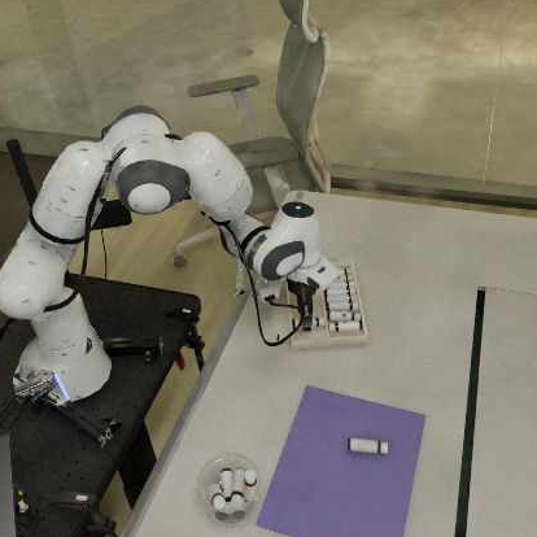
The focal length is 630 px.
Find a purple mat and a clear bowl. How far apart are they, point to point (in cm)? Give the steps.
Purple mat: pixel (322, 513), depth: about 118.3 cm
Clear bowl: pixel (215, 463), depth: about 122.4 cm
Gap in the image plane: about 21.4 cm
Depth gap = 122.4 - 118.3 = 4.1 cm
Distance = sqrt(gap in the image plane^2 + depth gap^2) = sqrt(21.4^2 + 4.1^2) = 21.8 cm
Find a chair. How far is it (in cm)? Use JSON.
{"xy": [302, 75], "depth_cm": 252.1}
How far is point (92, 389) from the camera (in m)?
1.370
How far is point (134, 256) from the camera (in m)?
2.986
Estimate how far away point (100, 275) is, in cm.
290.0
